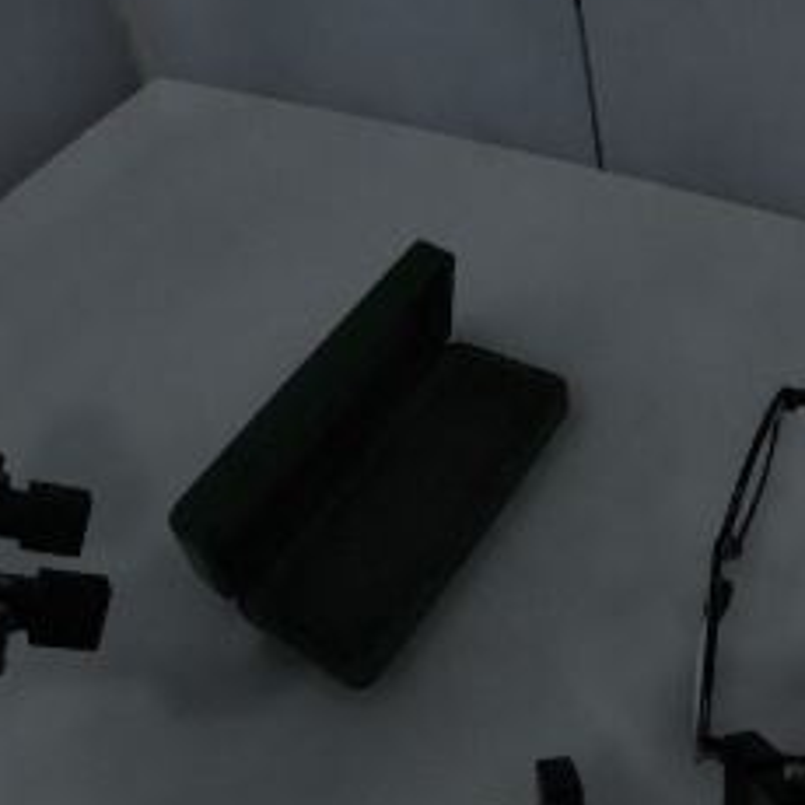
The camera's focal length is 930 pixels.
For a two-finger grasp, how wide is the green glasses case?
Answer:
9.9 cm
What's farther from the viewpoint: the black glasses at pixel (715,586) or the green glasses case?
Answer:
the green glasses case
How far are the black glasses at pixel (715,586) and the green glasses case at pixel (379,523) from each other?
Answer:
15.4 cm
